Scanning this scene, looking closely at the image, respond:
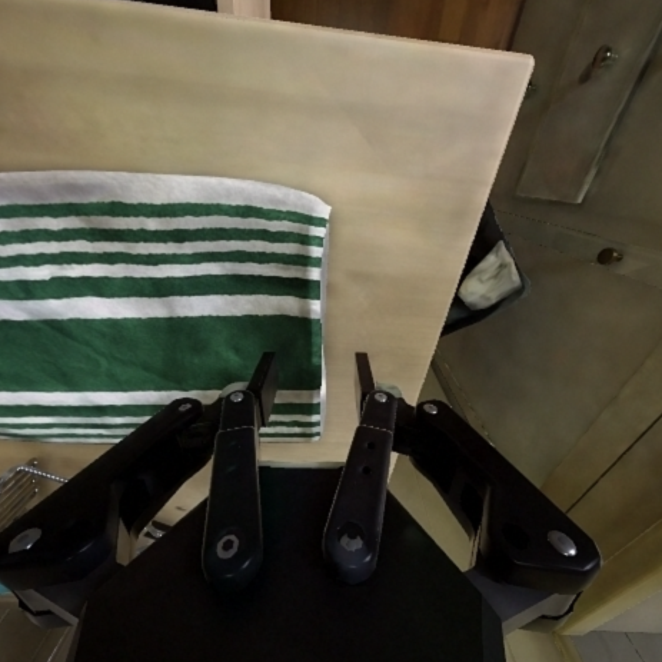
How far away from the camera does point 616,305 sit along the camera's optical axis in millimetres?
443

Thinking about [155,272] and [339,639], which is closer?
[339,639]

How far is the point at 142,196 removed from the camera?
0.123m

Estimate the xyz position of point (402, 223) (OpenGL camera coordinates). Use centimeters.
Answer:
(3.5, 5.3, -13.5)

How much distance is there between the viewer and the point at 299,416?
19.5 cm

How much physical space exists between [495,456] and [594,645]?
29.42 inches

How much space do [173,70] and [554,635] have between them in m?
0.855

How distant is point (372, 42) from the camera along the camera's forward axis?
10.2 cm

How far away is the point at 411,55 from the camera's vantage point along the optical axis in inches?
4.10

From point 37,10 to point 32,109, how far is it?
3.3 centimetres

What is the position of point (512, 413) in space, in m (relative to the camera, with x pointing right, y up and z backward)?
(0.430, -0.196, -0.657)

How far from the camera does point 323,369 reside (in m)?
0.180

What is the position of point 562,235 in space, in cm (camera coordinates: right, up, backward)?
(46.5, 19.3, -55.3)

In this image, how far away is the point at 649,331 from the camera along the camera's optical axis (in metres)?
0.397

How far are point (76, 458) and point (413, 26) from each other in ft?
3.791

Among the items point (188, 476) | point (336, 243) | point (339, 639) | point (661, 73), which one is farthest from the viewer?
point (661, 73)

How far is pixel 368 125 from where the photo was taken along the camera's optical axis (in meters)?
0.115

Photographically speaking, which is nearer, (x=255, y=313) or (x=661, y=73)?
(x=255, y=313)

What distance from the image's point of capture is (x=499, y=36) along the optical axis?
752 mm

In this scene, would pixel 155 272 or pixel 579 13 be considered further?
pixel 579 13

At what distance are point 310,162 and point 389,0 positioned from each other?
1.010 metres

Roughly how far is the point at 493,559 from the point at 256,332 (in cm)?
13.6

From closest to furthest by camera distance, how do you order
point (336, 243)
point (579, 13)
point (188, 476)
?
point (188, 476)
point (336, 243)
point (579, 13)
